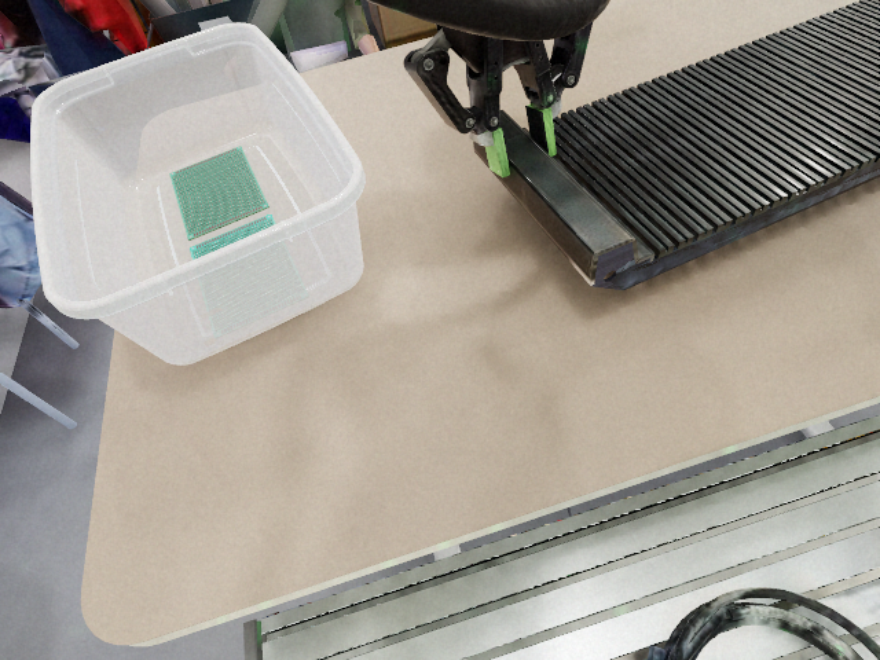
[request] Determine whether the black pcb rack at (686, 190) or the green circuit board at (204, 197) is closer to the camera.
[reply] the black pcb rack
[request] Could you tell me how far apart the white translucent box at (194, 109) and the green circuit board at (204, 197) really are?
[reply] approx. 104 mm
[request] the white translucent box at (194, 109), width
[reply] approx. 218 mm
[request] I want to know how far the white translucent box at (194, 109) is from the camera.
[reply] approx. 558 mm
